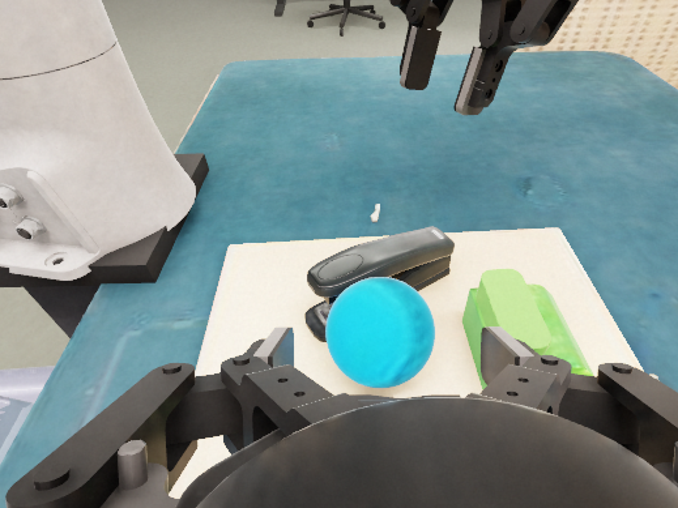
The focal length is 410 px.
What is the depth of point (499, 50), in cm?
22.3
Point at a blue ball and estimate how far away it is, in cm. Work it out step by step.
Position in the image: (375, 329)
Endpoints: (380, 276), (380, 387)
Apparent size = 387 - 276 = 111 px
True size ≈ 6.4 cm
Depth = focal length · true size / apparent size = 410 · 6.4 / 111 = 23.6 cm
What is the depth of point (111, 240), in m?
0.330
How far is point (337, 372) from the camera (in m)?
0.268
